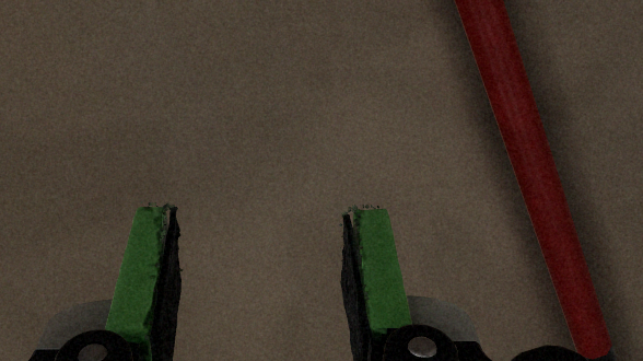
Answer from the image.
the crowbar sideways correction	8.8 centimetres right.
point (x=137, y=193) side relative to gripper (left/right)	Left.
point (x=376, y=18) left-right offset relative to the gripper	3.2 centimetres right.
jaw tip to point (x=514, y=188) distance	9.7 centimetres.
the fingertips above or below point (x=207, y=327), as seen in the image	Above.
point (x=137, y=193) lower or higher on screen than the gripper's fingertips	Higher.
